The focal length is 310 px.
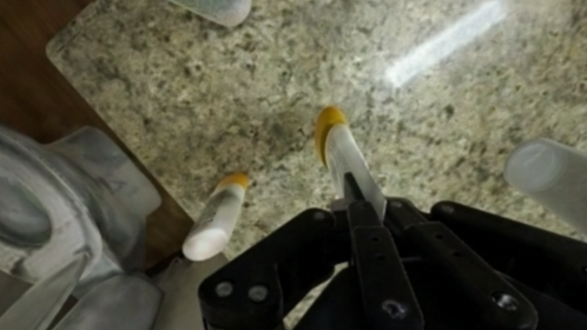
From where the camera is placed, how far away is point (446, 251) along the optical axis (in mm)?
88

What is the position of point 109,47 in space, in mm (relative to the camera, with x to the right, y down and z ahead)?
(-176, -112, 293)

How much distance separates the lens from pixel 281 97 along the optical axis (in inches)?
12.17

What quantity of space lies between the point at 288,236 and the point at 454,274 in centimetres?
5.2

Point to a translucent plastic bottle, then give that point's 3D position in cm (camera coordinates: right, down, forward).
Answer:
[551,187], at (22.5, 2.0, 26.7)

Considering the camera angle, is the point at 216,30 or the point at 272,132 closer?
the point at 216,30

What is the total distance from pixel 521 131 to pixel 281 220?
276 mm

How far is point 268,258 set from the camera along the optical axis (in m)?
0.10

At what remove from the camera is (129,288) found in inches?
34.23

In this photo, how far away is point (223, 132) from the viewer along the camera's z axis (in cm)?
32.2

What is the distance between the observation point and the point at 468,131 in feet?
1.05

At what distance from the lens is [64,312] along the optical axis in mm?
1253

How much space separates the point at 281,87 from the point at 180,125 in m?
0.11

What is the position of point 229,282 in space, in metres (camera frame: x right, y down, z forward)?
(-0.018, 0.033, 0.086)

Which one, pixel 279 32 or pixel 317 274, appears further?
pixel 279 32

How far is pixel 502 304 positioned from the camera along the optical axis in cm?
6.8

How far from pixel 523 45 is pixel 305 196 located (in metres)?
0.26

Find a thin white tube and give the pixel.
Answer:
(343, 147)

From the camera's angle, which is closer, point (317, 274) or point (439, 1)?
point (317, 274)
